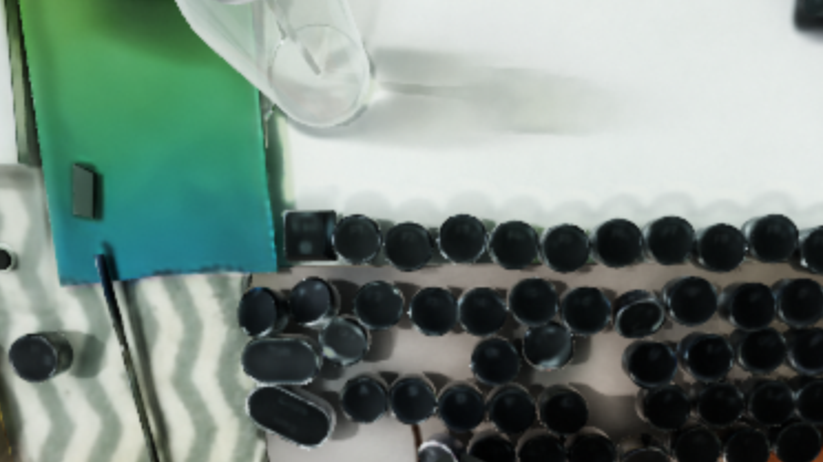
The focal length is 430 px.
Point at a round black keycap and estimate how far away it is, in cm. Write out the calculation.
Location: (262, 310)
Edge pixels: (263, 287), (263, 338)
Apparent size = 338 - 287 = 51 px
Physical size: about 1.6 cm
Depth = focal length * physical size / apparent size = 430 * 1.6 / 51 = 13.5 cm
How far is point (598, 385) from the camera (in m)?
0.153
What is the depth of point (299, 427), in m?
0.144
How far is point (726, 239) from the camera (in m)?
0.141
